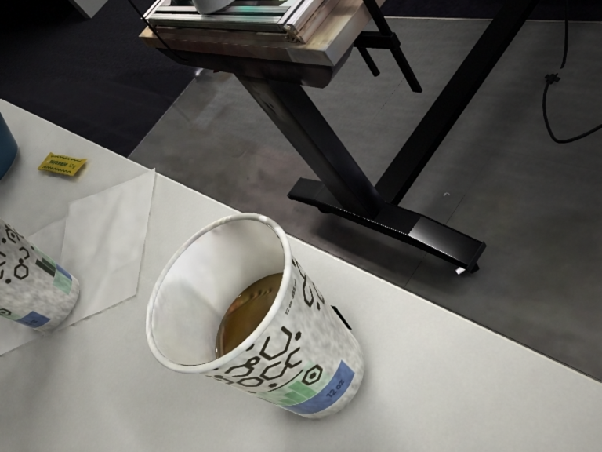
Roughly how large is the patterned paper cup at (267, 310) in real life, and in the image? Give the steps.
Real size ≈ 12.2 cm
Opposite edges: (160, 273), (357, 341)
Apparent size = √((357 − 160)² + (341 − 273)²) = 208 px
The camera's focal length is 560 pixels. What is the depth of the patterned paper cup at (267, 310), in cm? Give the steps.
Depth = focal length × real size ÷ apparent size = 560 × 12.2 ÷ 208 = 32.8 cm
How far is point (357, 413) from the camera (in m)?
0.33
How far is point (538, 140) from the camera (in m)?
1.44
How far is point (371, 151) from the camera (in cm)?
174.5
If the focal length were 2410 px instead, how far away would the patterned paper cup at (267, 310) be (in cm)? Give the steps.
Depth = focal length × real size ÷ apparent size = 2410 × 12.2 ÷ 208 = 141.4 cm
